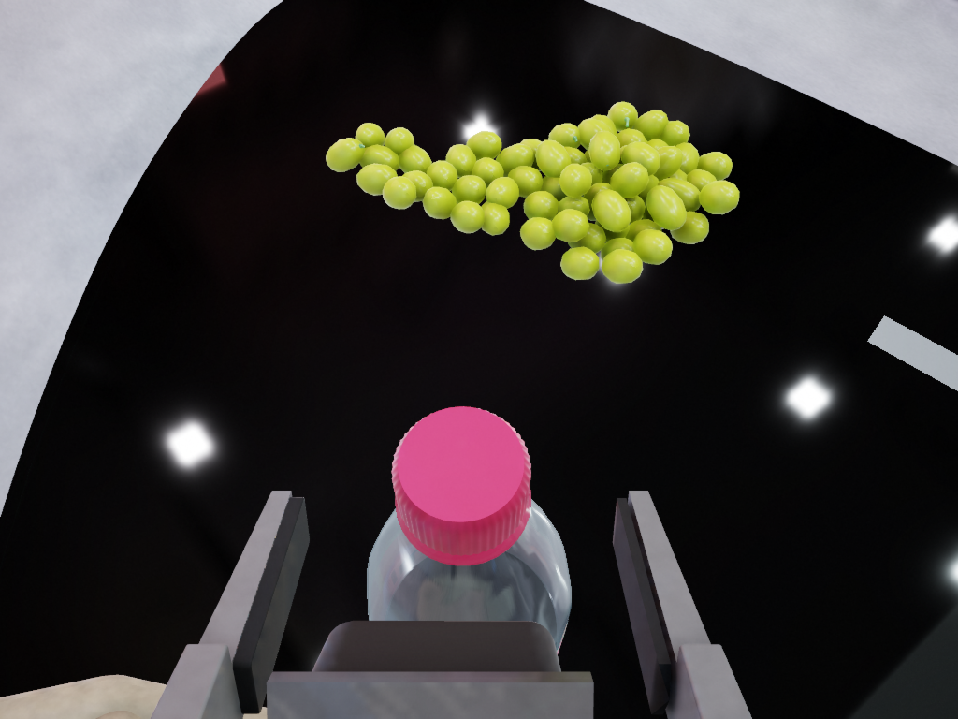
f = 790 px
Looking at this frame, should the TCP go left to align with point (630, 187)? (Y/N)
N.

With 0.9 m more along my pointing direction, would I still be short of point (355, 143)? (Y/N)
N.

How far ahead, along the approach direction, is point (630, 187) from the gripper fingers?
338 mm.

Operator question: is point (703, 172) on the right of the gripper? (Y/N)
Y.

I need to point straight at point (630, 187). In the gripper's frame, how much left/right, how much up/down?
96 mm to the right; 19 mm down.

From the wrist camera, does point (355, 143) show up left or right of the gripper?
Left.

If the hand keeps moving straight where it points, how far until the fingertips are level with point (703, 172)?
370 mm.

